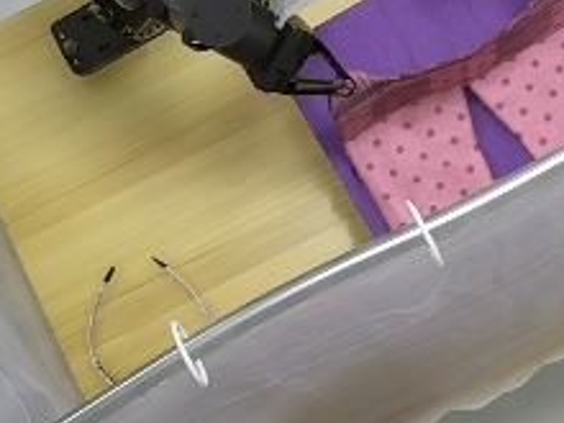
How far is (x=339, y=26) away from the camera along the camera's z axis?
1663 mm

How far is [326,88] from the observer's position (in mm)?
1441

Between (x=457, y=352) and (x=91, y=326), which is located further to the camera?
(x=91, y=326)

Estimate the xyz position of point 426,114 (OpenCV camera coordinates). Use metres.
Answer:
(0.149, -0.100, 1.618)

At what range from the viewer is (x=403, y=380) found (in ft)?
4.979

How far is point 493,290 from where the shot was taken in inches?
53.43

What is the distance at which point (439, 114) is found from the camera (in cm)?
161.9

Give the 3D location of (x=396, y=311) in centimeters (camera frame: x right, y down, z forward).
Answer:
(9.0, 7.9, 124.6)

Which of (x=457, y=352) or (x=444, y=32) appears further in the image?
(x=444, y=32)

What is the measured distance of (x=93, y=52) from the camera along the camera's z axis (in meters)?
1.762

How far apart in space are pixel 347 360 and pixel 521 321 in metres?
0.242

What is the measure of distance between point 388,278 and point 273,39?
333 millimetres

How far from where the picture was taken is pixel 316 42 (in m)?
1.425

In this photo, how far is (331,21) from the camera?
1.665m

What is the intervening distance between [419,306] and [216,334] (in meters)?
0.293

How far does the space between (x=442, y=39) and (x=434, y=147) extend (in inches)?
4.66

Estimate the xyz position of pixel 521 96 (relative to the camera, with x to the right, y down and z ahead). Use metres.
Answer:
(0.248, -0.119, 1.619)

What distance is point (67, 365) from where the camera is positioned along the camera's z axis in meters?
1.815

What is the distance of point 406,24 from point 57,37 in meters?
0.399

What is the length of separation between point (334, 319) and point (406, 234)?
244 mm
